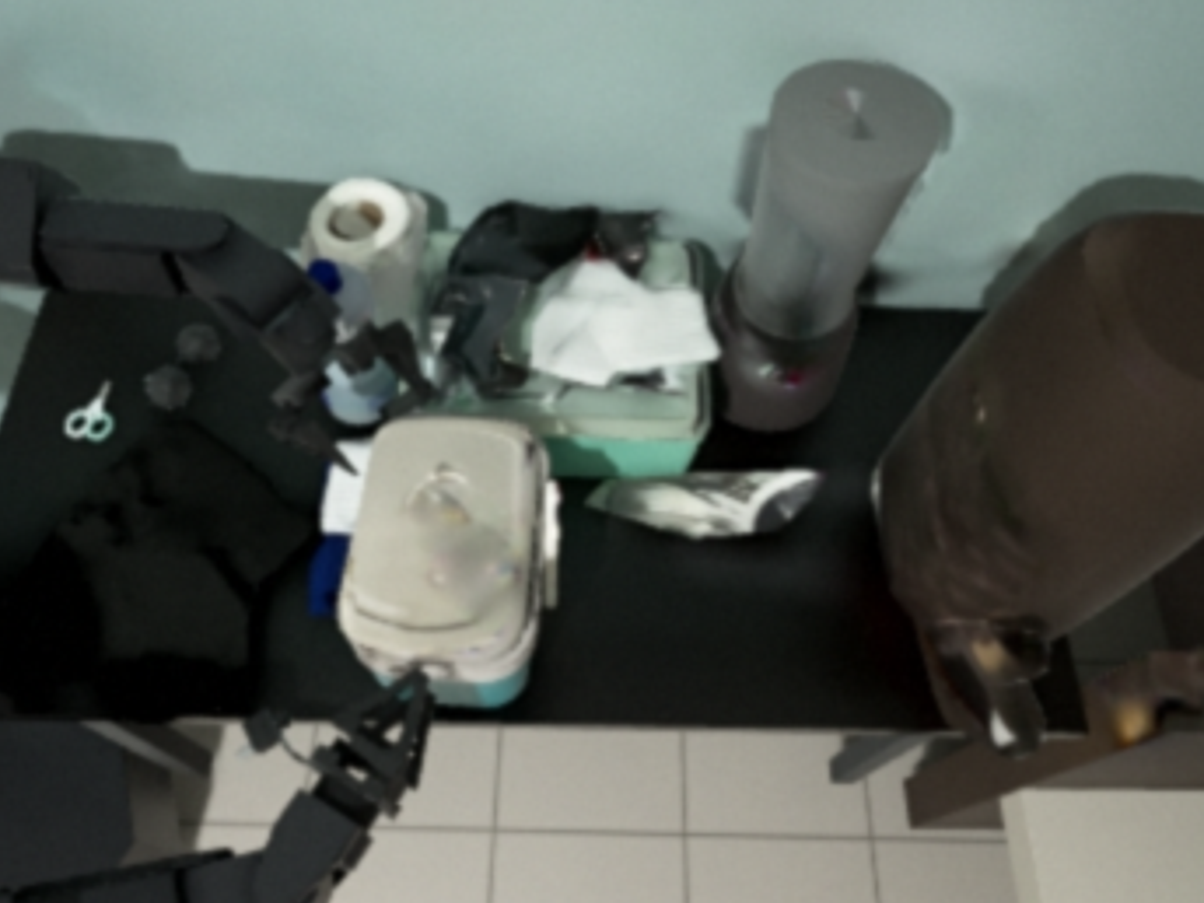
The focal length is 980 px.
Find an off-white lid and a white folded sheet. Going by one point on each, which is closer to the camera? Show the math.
Off-white lid: pixel (453, 495), depth ≈ 89.1 cm
White folded sheet: pixel (600, 306), depth ≈ 107.2 cm
Compare the depths: 89.1 < 107.2
Closer to the camera: off-white lid
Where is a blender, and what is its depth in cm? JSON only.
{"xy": [883, 141], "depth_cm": 84.1}
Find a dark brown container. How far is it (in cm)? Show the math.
Location: (1027, 481)
Edge pixels: (982, 322), (1198, 538)
Apparent span = sqrt((1198 - 982)^2 + (538 - 322)^2) = 305 px
True span ≈ 25.0 cm
Depth = focal length * true span / apparent span = 980 * 25.0 / 305 = 80.3 cm
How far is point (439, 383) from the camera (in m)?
1.032
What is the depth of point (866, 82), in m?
0.877
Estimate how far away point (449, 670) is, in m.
0.848
